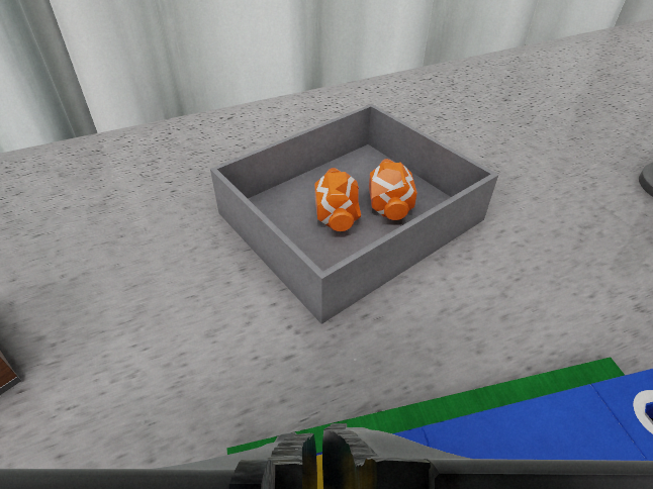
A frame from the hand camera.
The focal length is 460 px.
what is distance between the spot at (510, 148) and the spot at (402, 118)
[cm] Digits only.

8.5

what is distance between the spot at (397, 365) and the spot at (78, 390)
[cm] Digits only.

14.1

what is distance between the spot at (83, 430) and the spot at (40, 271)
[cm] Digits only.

10.4

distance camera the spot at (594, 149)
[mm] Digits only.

336

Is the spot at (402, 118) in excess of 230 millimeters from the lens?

yes

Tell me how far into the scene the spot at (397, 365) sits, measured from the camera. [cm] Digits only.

21.0

